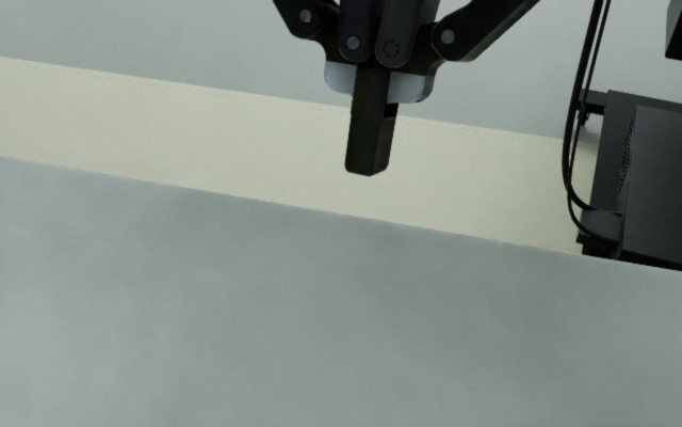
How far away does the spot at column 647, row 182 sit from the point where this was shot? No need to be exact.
1.3 metres.
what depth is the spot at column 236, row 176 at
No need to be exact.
1.6 metres.
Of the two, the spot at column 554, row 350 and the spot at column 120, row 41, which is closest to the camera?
The spot at column 554, row 350.
